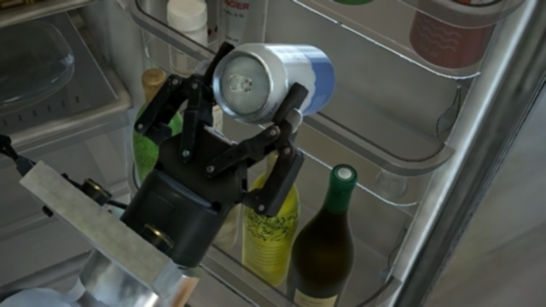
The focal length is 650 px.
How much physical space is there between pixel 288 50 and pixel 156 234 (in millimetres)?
192

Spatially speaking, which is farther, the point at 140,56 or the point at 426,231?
the point at 140,56

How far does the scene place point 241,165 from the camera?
0.52 meters

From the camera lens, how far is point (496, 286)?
1.66 meters

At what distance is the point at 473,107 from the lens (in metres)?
0.57

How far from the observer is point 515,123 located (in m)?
0.60

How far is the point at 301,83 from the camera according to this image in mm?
529

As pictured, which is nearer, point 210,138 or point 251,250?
point 210,138

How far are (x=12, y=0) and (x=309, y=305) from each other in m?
0.66

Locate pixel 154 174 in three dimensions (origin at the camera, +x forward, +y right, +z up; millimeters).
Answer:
(514, -94, -17)

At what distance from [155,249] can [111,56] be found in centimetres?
83.7

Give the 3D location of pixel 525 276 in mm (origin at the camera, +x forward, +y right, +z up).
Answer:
(1691, 659, -321)

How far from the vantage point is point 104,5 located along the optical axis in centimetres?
111.0

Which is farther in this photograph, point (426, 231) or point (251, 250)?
point (251, 250)

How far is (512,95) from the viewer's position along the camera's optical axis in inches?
22.97

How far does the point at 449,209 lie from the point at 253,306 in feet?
1.63

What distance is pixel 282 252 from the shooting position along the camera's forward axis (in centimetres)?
81.2
